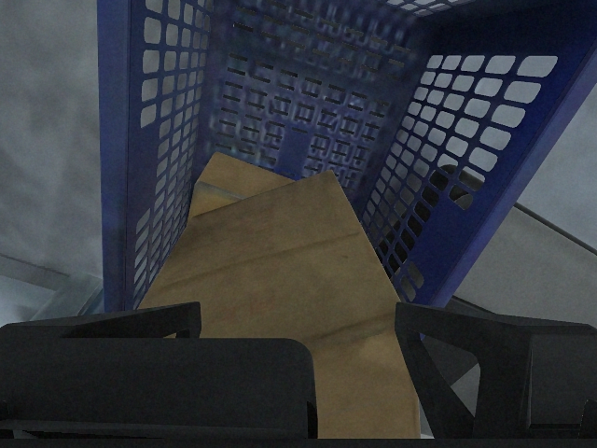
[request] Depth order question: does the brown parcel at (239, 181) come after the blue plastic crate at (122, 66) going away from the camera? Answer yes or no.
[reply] yes
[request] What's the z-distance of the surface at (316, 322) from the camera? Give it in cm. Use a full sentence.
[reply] The camera sees the surface at (316, 322) at a depth of 17.1cm.
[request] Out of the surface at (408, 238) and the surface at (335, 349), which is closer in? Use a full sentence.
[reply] From the camera's viewpoint, the closer of the surface at (408, 238) and the surface at (335, 349) is the surface at (335, 349).
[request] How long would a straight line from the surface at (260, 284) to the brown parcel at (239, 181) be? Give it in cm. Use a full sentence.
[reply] Between the surface at (260, 284) and the brown parcel at (239, 181), the distance is 23.4cm.
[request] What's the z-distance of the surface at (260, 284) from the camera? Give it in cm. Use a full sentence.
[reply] The distance between the lens and the surface at (260, 284) is 21.3cm.
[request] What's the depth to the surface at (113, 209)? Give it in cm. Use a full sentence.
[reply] The camera sees the surface at (113, 209) at a depth of 24.7cm.
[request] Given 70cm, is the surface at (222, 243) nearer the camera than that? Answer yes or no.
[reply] yes
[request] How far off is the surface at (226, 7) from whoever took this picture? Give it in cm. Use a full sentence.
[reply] Relative to the camera, the surface at (226, 7) sits at a depth of 39.5cm.
